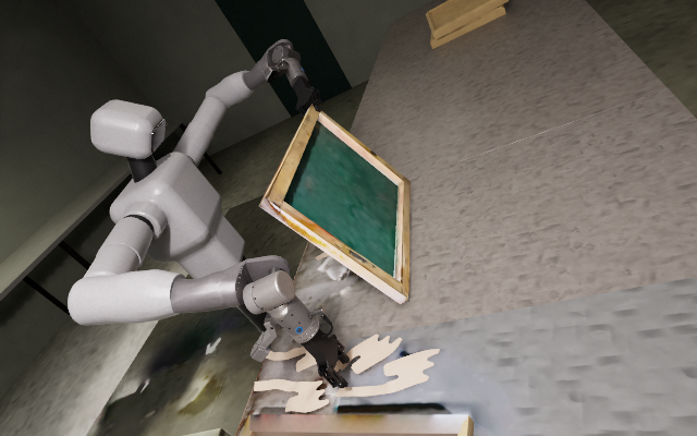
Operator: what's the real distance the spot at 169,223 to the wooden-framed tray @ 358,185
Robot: My estimate is 0.528m.
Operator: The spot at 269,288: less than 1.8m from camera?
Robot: yep
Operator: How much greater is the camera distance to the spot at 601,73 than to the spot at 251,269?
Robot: I'd say 0.540m.
